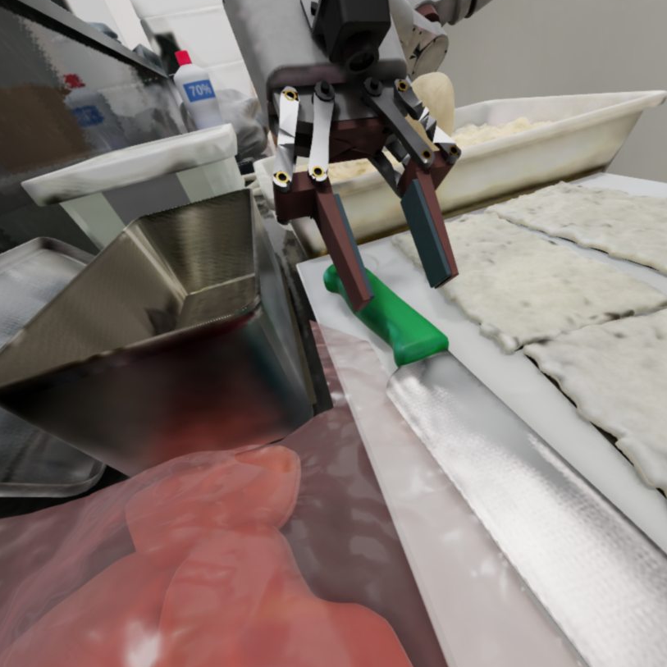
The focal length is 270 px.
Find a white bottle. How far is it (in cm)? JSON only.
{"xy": [199, 107], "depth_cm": 70.0}
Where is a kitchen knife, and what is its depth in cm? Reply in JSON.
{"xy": [629, 603], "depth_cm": 8.1}
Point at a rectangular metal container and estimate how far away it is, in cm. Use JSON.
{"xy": [91, 350], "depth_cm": 14.6}
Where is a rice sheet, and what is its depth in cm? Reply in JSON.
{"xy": [490, 287], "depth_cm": 19.9}
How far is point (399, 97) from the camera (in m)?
0.153
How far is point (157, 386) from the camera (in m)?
0.107
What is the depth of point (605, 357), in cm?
14.0
